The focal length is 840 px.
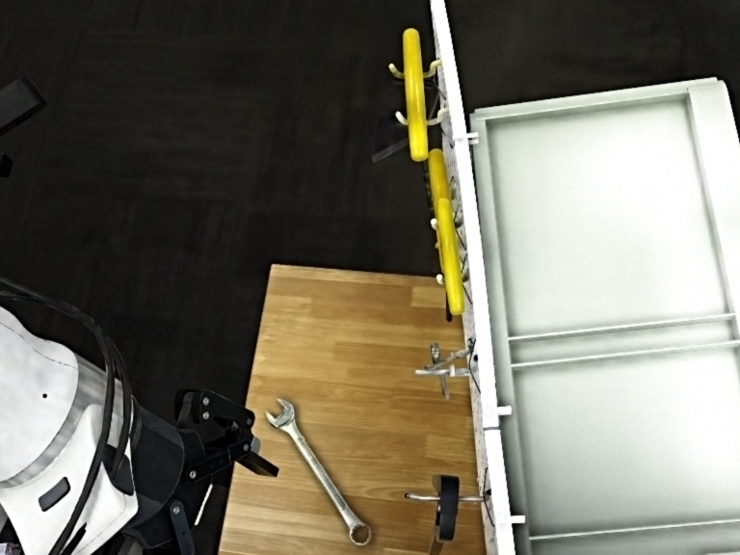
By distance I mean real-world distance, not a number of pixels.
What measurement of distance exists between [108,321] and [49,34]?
85.5 centimetres

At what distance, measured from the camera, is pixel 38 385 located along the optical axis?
0.464m

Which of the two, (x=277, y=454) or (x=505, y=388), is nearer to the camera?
(x=505, y=388)

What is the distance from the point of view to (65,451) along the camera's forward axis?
47.4cm

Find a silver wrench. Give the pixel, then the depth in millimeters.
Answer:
(316, 467), 1015 millimeters

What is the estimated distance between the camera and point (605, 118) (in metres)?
0.711

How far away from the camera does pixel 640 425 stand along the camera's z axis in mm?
620

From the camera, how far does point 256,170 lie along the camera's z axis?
203.1cm

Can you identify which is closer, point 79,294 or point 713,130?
point 713,130

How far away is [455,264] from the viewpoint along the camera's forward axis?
697mm

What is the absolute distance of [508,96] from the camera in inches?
79.31

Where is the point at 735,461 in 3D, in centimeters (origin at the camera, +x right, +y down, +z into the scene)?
(26.2, 13.1, 60.3)

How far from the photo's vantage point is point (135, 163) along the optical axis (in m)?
2.081

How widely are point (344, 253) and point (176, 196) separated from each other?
445mm

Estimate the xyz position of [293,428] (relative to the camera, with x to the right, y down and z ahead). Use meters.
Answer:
(-0.094, 0.185, 1.036)

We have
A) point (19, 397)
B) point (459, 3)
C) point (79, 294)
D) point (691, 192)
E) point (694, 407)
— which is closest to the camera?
point (19, 397)

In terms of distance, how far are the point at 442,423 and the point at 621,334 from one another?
41.3 centimetres

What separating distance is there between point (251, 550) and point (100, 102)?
1.498 metres
